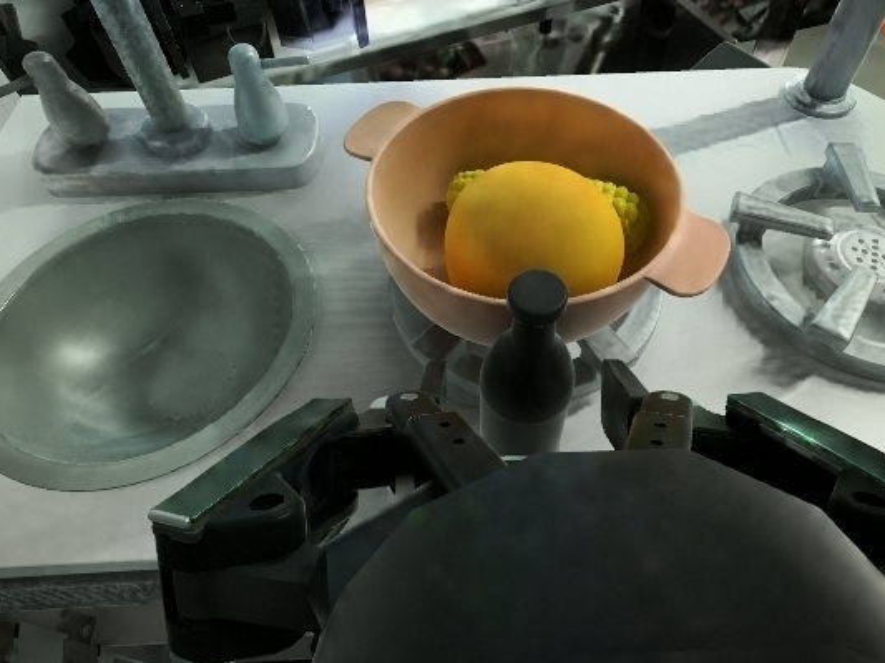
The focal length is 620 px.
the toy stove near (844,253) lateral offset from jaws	Right 16.5 cm
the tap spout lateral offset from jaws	Left 18.2 cm
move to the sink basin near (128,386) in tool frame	Left 20.4 cm; down 4.1 cm; forward 12.6 cm
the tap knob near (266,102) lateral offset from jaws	Left 12.6 cm
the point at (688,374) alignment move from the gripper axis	Right 8.0 cm; down 1.7 cm
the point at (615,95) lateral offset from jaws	Right 7.4 cm
